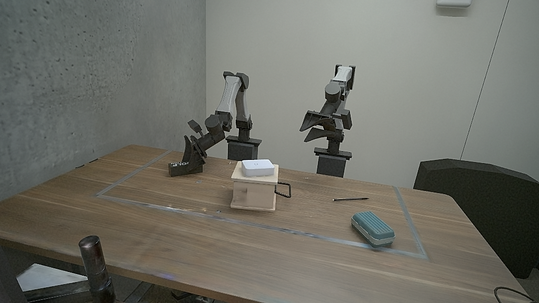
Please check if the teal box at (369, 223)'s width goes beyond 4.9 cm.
Yes

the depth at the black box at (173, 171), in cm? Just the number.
112

